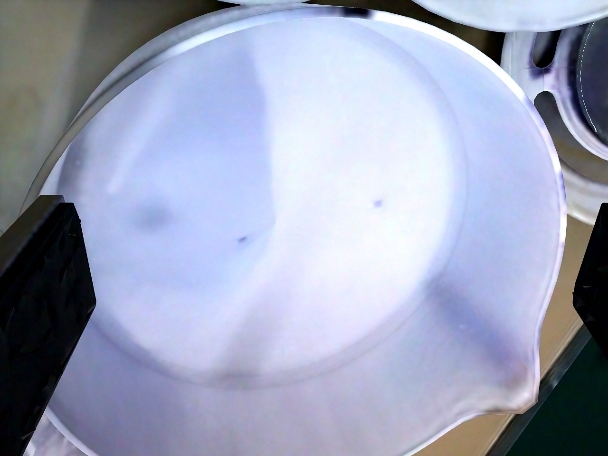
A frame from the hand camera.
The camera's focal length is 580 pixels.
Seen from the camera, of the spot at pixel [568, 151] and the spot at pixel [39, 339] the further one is the spot at pixel [568, 151].
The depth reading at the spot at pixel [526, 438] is 37.7 cm.
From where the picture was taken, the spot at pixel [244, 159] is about 22.1 cm away.
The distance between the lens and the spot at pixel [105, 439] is 19.9 cm.
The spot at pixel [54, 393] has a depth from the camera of 18.4 cm.
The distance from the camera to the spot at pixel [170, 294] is 24.0 cm.
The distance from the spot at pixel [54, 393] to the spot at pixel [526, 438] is 30.6 cm.
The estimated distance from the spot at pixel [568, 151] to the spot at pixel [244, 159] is 15.0 cm.
